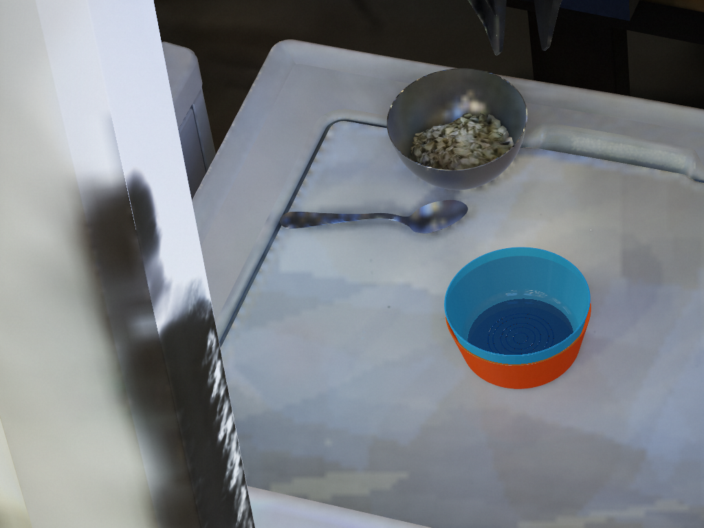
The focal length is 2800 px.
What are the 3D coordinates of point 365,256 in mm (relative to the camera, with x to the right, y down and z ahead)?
(12, -7, 2412)

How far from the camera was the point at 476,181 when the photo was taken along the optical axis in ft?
7.88

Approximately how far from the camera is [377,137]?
250.5cm

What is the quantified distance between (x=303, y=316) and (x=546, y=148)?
0.29m

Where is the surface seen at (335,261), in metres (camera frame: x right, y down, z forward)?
(-0.014, -0.002, 2.411)

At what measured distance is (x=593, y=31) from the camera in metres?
3.01

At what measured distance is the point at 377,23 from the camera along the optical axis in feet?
12.99

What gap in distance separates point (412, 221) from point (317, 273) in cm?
9.7

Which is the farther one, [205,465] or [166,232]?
[205,465]

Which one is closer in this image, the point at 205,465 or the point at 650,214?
the point at 205,465

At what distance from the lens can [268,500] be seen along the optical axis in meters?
2.01

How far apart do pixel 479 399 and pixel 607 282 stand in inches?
6.40

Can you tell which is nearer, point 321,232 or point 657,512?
point 657,512

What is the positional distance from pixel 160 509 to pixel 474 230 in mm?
952

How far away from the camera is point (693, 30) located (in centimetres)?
292.7

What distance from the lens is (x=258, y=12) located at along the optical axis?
400.0cm

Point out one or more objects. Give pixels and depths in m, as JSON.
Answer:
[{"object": "metal spoon", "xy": [428, 214], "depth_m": 2.429}, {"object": "orange bowl", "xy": [504, 372], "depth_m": 2.266}, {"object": "blue bowl", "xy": [509, 290], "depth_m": 2.346}, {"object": "grey bowl", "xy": [427, 104], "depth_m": 2.474}, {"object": "oats", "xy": [493, 132], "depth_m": 2.461}]

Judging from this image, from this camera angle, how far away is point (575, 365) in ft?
7.57
